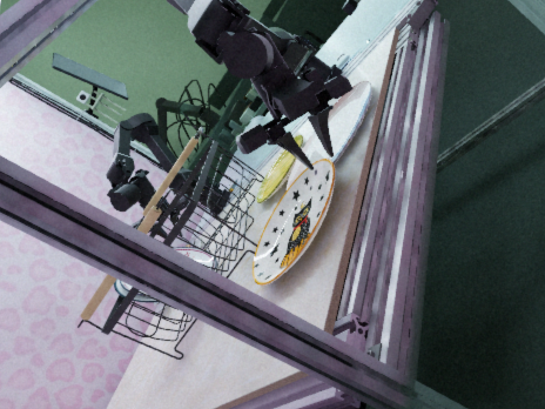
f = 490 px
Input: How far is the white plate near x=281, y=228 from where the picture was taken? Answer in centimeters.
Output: 82.5 cm
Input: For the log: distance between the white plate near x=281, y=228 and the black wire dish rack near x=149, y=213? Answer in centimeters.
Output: 21.5 cm
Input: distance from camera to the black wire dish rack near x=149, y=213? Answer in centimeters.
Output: 83.6 cm
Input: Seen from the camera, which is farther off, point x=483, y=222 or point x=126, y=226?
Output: Point x=483, y=222
